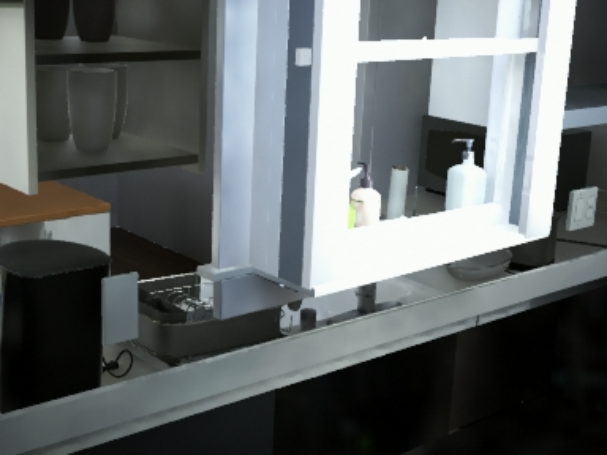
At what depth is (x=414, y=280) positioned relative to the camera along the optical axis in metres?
2.919

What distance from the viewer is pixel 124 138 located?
6.900ft

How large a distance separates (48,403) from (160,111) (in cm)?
61.8

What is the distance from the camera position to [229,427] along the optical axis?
2.223 m

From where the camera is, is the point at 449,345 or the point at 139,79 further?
the point at 449,345

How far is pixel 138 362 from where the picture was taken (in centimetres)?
225.6

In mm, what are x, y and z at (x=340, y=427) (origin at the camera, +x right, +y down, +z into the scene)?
(123, 661, 3356)

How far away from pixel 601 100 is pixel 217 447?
1561 mm

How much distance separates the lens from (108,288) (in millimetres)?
1898

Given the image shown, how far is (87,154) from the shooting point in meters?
1.922

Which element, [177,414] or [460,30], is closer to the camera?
[177,414]

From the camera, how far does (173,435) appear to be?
2.120 meters

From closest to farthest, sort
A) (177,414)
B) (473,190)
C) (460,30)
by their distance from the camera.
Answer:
(177,414), (473,190), (460,30)

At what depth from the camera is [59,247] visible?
6.513ft

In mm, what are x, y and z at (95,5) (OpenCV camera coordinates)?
(-395, -422, 1928)

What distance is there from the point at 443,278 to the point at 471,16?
751 millimetres

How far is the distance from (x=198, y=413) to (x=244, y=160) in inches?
21.68
